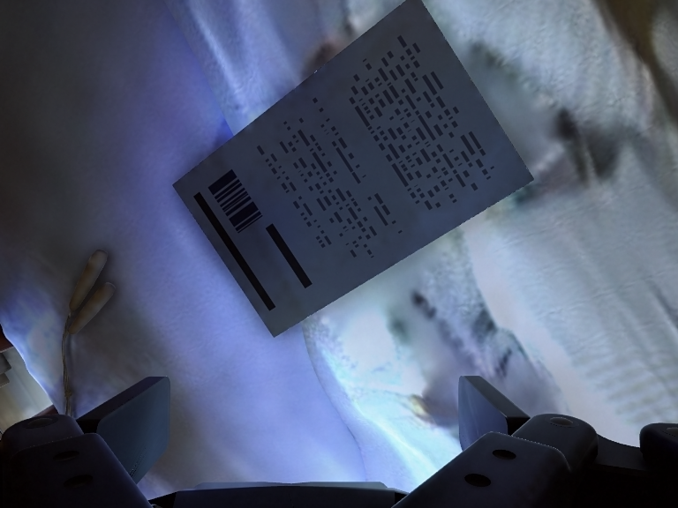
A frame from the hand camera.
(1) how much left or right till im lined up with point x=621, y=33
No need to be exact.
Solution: right by 17cm
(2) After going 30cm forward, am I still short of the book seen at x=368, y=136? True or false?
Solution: false
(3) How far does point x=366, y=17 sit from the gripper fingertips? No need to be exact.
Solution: 22cm
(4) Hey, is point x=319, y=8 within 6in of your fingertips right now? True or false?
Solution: false
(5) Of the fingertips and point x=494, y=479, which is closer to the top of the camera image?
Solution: the fingertips
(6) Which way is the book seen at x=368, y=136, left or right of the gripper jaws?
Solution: right
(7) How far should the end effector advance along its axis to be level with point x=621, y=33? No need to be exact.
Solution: 10cm
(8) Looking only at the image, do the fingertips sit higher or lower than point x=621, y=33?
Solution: lower
